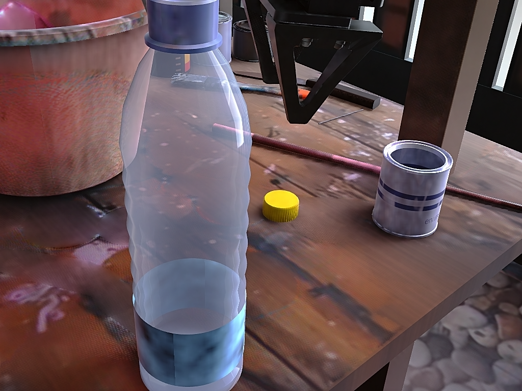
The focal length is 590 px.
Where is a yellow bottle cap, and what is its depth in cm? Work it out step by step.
Location: (288, 205)
Edge pixels: (262, 204), (298, 207)
Apparent size = sqrt((298 - 262)**2 + (207 - 204)**2) = 36 px
True size ~ 3.1 cm
Distance = focal length * true size / apparent size = 590 * 3.1 / 36 = 50.8 cm
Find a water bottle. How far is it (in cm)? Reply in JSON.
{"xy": [175, 126], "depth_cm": 24.5}
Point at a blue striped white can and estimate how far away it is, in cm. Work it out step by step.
Location: (415, 188)
Edge pixels: (398, 236), (421, 141)
Apparent size = sqrt((421 - 398)**2 + (236 - 141)**2) = 98 px
True size ~ 8.3 cm
Distance = focal length * true size / apparent size = 590 * 8.3 / 98 = 50.0 cm
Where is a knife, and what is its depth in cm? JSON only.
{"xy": [341, 91], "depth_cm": 72.8}
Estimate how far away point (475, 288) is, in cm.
46.9
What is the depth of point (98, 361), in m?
0.365
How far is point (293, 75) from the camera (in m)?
0.368
